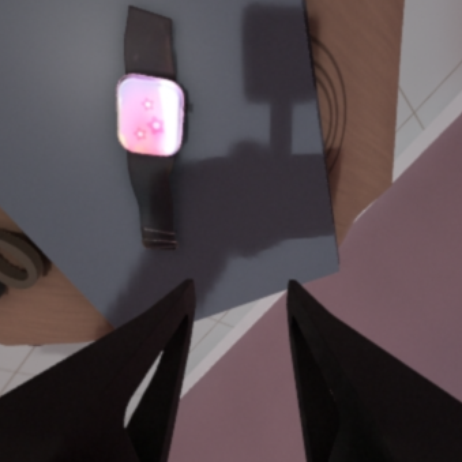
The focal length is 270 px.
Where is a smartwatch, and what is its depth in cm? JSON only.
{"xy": [160, 127], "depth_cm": 15.7}
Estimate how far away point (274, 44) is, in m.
0.16
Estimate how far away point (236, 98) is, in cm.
16.9
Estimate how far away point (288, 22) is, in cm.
15.3
